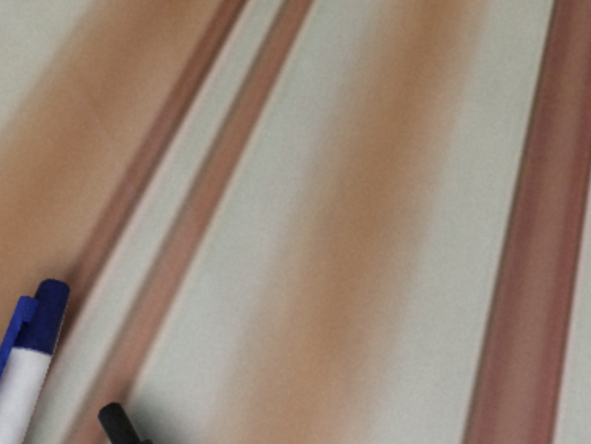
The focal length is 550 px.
I need to know: is pixel (123, 399) over 9 cm from the camera? Format: JSON
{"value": true}

Report the depth value at pixel (251, 380). (Unit: centimeters) Format: JSON
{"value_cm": 14.3}

Tell which is farther away: pixel (323, 436) or pixel (153, 114). Format: JSON
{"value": "pixel (153, 114)"}

Camera distance of pixel (338, 145) (centimeters)? Format: JSON
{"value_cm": 17.4}

In the actual world, pixel (123, 399) is how far from pixel (338, 145) (centimeters)? Format: JSON
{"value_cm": 9.5}

Please tell me the depth of pixel (334, 140) as seen from the camera. (Unit: centimeters) Format: JSON
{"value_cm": 17.5}

What's the depth of pixel (495, 55) in this frame (centimeters)? Format: JSON
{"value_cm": 19.4}

